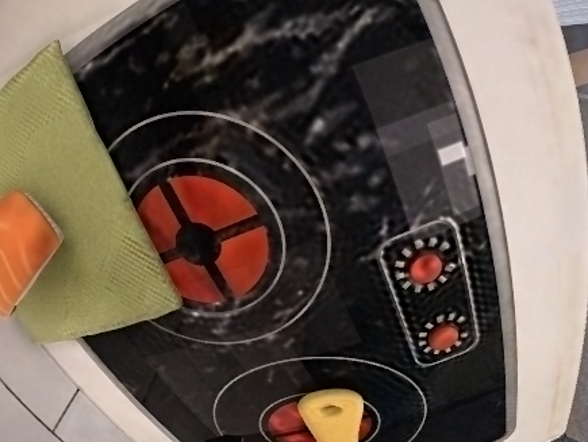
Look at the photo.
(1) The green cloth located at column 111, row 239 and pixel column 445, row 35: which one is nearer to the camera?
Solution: Pixel column 445, row 35.
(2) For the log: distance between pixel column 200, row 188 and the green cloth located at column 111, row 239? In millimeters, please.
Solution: 40 millimeters.
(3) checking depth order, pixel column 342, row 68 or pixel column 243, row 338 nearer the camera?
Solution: Pixel column 342, row 68.
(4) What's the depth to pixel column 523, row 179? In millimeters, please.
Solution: 108 millimeters.
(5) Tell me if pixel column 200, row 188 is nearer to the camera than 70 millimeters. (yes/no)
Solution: No.
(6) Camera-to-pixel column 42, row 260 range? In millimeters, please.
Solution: 102 millimeters.
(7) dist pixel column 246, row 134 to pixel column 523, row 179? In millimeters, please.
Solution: 97 millimeters.
